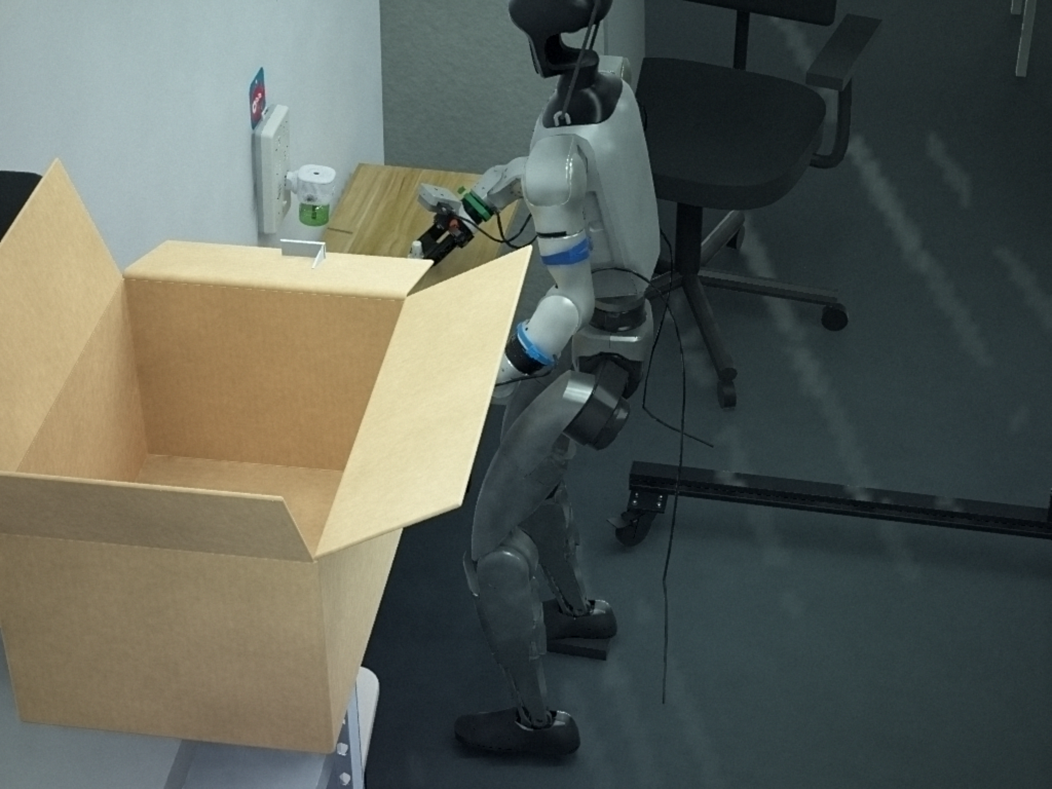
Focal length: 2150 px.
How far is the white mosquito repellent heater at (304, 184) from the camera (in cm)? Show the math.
Actual span ≈ 7.3 cm
Edge pixels: (285, 183), (334, 186)
Span in the image = √((334 - 285)² + (186 - 183)²) = 49 px
Depth = focal length · actual span / span in the image = 2150 · 7.3 / 49 = 320.3 cm
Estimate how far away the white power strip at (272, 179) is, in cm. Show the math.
Actual span ≈ 19.0 cm
Edge pixels: (271, 104), (274, 234)
Span in the image = √((274 - 271)² + (234 - 104)²) = 130 px
Depth = focal length · actual span / span in the image = 2150 · 19.0 / 130 = 314.2 cm
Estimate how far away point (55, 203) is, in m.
1.53
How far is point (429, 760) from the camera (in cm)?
349.8
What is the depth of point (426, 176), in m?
3.69
